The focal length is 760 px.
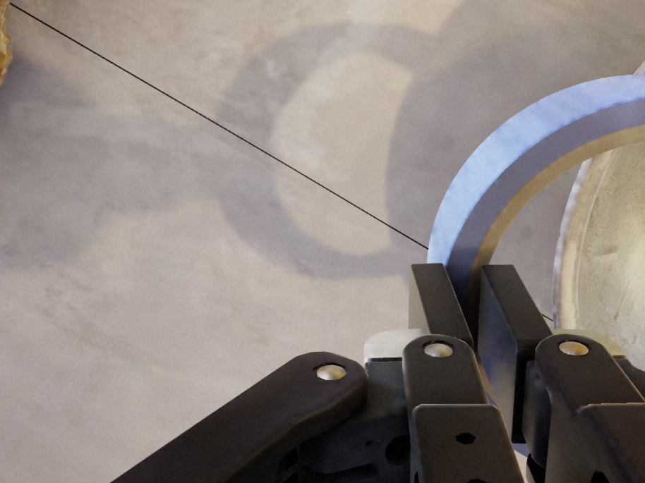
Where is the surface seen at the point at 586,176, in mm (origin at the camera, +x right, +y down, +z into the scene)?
(71, -17, 206)

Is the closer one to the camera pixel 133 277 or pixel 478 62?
pixel 478 62

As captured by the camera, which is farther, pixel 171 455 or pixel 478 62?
pixel 478 62

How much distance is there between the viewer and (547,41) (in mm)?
275

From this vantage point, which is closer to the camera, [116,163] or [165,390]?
[116,163]

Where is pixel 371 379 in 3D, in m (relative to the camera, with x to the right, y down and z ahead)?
(0.008, 0.023, 0.127)

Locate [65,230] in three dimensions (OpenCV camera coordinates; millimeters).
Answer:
(-102, -4, 302)

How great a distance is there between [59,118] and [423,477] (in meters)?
0.23

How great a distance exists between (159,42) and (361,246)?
0.11 m

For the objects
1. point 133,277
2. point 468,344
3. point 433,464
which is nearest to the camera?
point 433,464

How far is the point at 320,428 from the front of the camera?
11.2 cm

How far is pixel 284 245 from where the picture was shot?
30.5 cm

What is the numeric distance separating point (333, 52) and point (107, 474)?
0.701 ft

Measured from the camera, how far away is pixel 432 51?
27.6 centimetres

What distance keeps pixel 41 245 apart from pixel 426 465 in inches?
9.76

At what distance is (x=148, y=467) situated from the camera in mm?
99

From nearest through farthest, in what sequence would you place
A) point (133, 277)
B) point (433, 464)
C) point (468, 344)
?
1. point (433, 464)
2. point (468, 344)
3. point (133, 277)

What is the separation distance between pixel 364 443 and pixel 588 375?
0.118ft

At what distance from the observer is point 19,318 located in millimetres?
317

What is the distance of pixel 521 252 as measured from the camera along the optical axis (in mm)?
306

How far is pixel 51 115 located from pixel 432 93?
142 millimetres

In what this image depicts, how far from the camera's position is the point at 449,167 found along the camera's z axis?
293 mm

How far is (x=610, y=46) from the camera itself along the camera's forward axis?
275 millimetres
